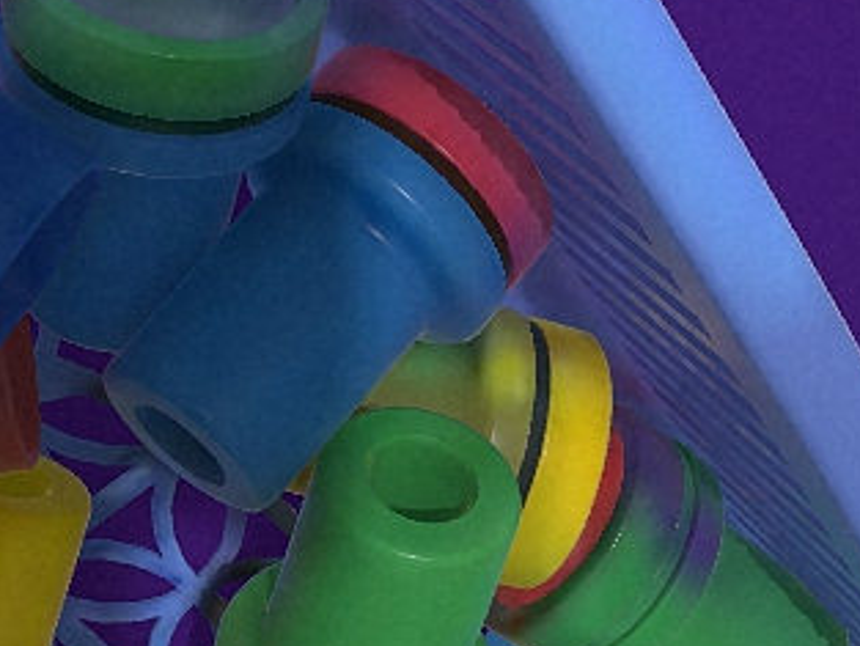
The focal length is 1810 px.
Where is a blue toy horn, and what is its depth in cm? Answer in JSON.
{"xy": [402, 188], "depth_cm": 12.7}
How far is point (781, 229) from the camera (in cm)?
11.2
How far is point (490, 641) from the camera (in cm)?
17.5
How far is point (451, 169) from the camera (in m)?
0.129
